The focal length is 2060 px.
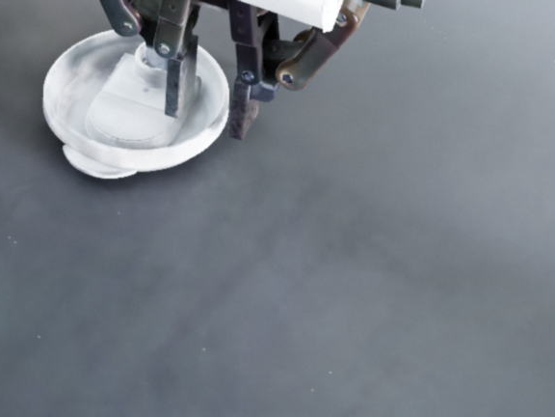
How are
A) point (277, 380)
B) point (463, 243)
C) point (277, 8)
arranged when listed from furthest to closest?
point (463, 243) > point (277, 380) > point (277, 8)

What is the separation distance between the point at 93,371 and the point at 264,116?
7.05 inches

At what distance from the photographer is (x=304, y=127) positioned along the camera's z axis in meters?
1.00

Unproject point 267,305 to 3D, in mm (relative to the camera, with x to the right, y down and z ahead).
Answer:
(-5, 43, 918)

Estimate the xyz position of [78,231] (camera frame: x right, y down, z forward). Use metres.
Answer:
(-0.091, 0.010, 0.941)

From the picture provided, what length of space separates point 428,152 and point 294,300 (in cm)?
11.9

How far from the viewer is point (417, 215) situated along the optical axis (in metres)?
0.96

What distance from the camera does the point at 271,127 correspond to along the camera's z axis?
99.7 cm

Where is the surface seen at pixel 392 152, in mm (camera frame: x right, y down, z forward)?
(55, -27, 992)

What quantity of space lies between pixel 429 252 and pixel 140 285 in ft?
0.44

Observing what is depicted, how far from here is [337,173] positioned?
3.213 feet

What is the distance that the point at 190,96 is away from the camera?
975 millimetres

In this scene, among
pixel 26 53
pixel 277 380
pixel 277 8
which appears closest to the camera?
pixel 277 8

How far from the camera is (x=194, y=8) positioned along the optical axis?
94.2cm

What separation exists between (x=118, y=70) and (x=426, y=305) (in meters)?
0.20

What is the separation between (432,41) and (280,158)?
0.12 metres

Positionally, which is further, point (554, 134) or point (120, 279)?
point (554, 134)

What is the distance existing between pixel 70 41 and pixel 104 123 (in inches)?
2.81

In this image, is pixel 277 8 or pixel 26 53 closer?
pixel 277 8

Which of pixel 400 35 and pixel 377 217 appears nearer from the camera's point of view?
pixel 377 217

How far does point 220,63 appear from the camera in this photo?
3.367ft

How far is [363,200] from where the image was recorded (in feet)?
3.18

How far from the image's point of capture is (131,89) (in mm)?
994
